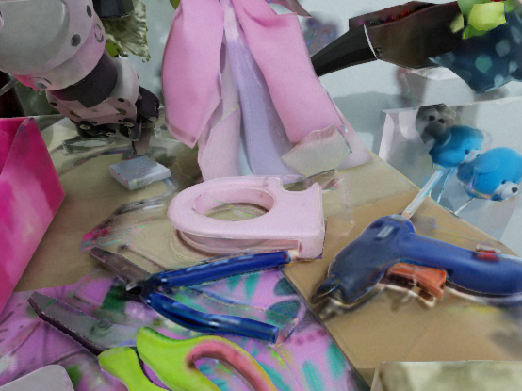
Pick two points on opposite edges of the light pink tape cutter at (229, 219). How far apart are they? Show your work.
True size: about 12.7 cm
Endpoints: (168, 219), (324, 219)
Size in pixels = 324 - 168 = 156 px
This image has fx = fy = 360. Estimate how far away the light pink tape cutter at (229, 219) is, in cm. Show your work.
Depth = focal length * true size / size in pixels = 360 * 12.7 / 156 = 29.3 cm
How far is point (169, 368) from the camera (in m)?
0.198
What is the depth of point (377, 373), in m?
0.152
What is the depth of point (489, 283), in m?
0.233
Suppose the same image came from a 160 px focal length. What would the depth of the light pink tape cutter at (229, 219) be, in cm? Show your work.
Depth = focal length * true size / size in pixels = 160 * 12.7 / 156 = 13.0 cm
